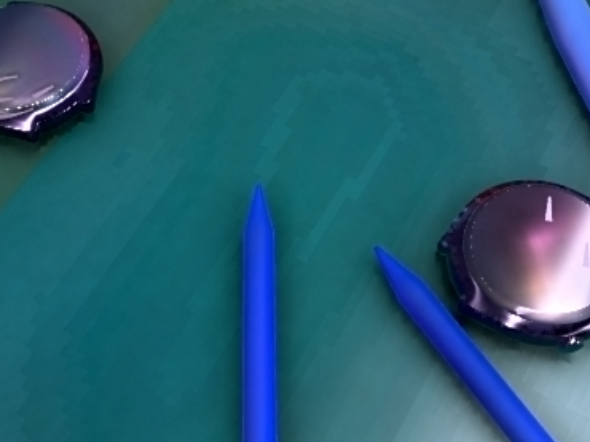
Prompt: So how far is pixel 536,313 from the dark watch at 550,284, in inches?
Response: 0.4in

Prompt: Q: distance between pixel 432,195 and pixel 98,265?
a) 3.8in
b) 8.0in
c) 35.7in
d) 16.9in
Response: a

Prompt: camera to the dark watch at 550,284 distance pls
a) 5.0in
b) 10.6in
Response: b

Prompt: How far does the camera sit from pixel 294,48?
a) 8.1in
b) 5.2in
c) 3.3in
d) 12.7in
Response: d

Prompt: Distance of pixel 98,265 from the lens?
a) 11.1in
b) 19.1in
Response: a

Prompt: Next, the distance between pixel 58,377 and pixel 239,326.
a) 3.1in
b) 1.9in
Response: b

